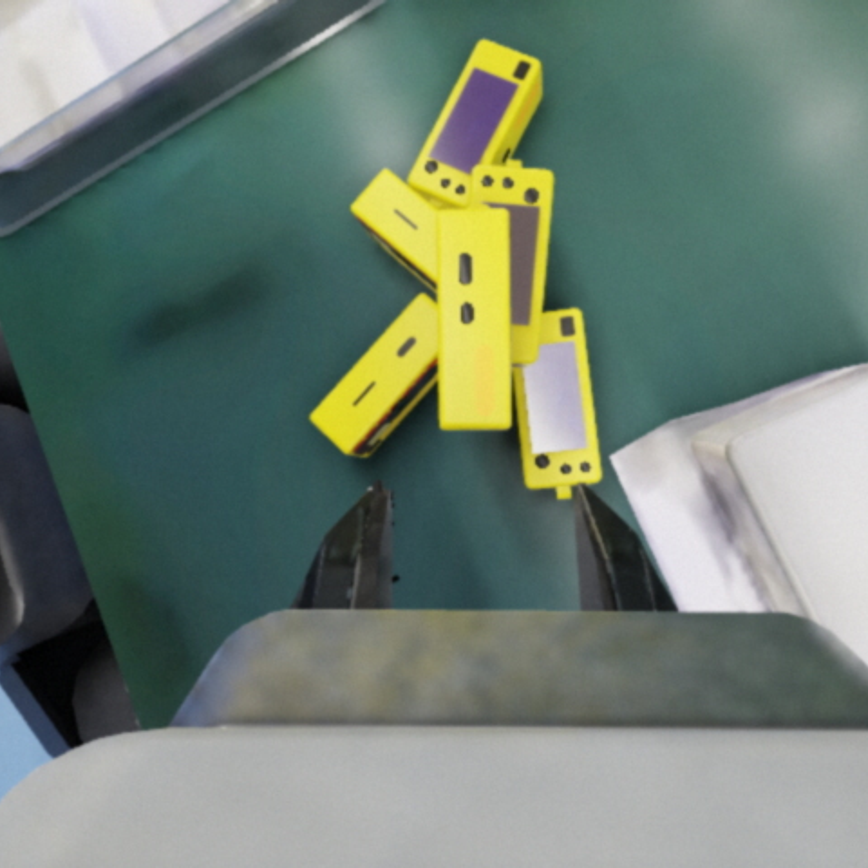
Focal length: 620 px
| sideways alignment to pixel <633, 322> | 6.0 cm right |
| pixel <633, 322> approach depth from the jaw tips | 10.1 cm |
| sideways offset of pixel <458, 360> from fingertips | 0.5 cm left |
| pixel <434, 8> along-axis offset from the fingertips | 21.1 cm |
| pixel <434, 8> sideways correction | 1.4 cm left |
